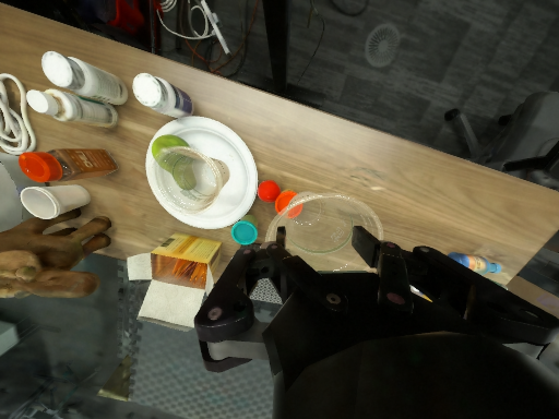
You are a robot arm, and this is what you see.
**Question:** Given the power strip at x=215, y=23 and the clear cup at x=178, y=186, return the one farther from the camera.
**Answer:** The power strip is further.

**Question:** depth check: the slim white bottle at x=69, y=107 vs the yellow open carton box at x=174, y=300, which is farther
**Answer:** The yellow open carton box is the farther one.

**Question:** depth of the red lid spice bottle at x=88, y=166
Answer in centimeters. No need to be exact.
**Answer:** The depth is 30 cm.

**Question:** Find the depth of the surface at x=440, y=143. Answer in centimeters. No need to be exact.
**Answer:** 129 cm or so.

**Question:** How much distance separates the camera from the surface at x=34, y=22 (centimeters)? No need to be exact.
**Answer:** Close to 28 cm.

**Question:** Checking: how far is the power strip at x=215, y=23 from the red lid spice bottle at x=88, y=166 (centimeters)? No need to be exact.
**Answer:** roughly 134 cm

